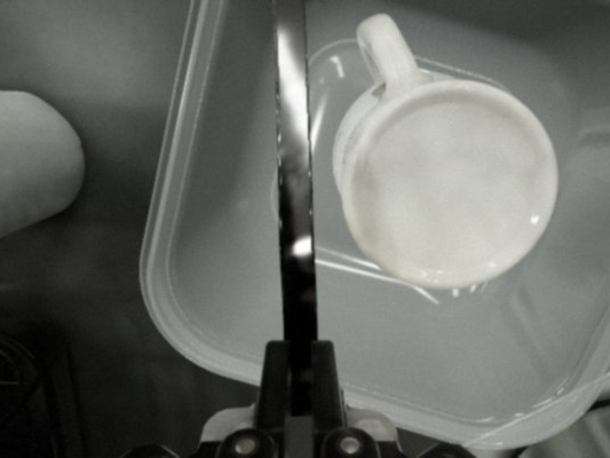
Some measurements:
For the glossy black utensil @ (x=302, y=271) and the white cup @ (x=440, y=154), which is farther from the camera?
the white cup

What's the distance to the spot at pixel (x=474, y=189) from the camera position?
17.7 centimeters

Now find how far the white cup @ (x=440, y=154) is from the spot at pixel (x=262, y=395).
9.9 centimeters

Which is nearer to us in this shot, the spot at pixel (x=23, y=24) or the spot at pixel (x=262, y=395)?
the spot at pixel (x=262, y=395)

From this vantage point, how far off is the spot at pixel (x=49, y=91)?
26.9 centimeters

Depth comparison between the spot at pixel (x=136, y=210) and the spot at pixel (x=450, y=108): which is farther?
the spot at pixel (x=136, y=210)

